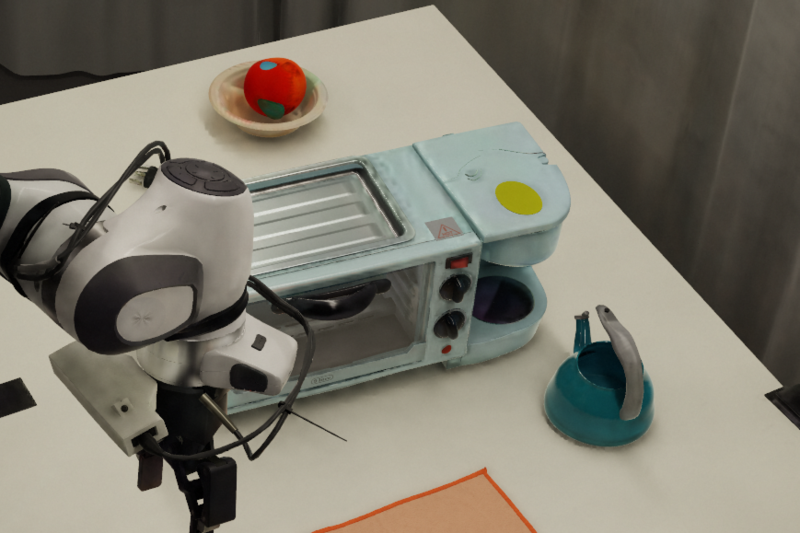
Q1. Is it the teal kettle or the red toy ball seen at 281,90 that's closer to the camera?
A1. teal kettle

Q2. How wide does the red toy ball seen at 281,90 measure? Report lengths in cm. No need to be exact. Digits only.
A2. 8

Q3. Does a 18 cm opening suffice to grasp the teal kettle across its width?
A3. Yep.

